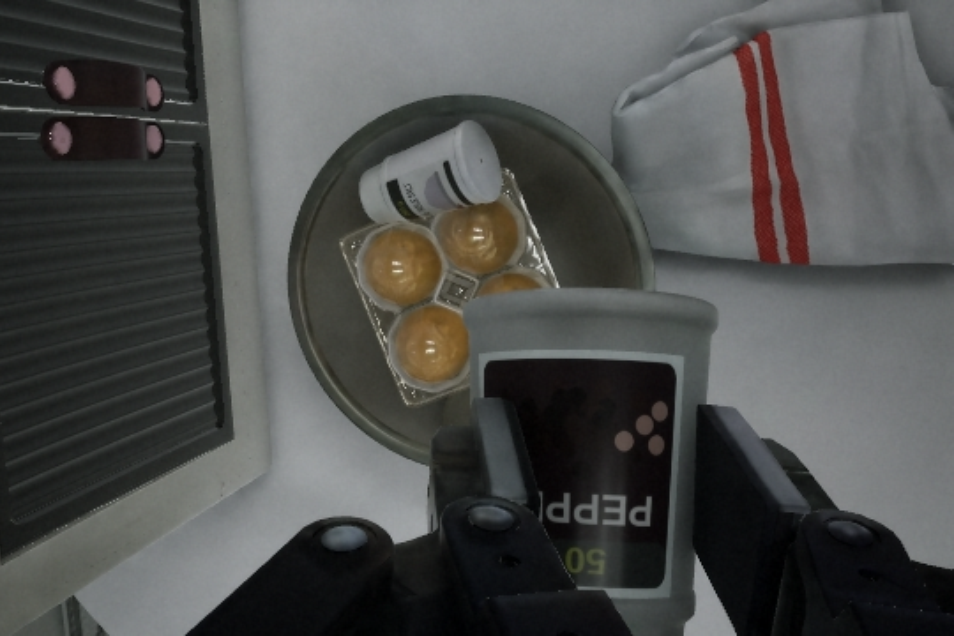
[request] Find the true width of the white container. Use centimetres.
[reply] 3.7 cm
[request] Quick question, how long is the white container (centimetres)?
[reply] 7.6 cm
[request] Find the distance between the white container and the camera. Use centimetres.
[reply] 50.3 cm
